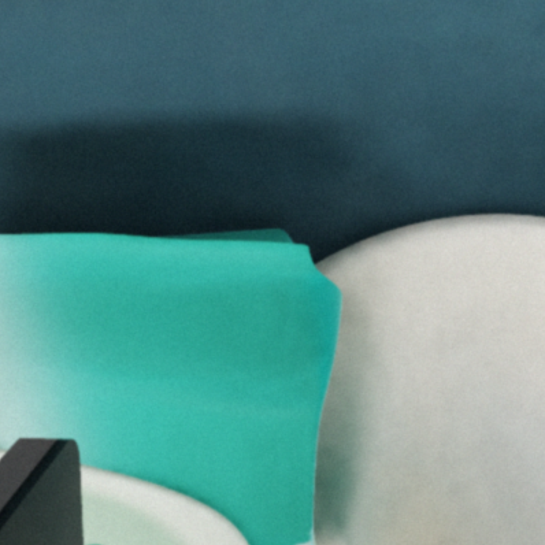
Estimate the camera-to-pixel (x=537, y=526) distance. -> 23.1 cm
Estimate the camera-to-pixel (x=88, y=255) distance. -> 22.6 cm
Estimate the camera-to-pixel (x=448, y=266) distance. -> 26.1 cm
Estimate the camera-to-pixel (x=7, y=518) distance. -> 12.1 cm
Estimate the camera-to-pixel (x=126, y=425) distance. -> 22.8 cm
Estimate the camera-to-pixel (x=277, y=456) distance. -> 22.6 cm
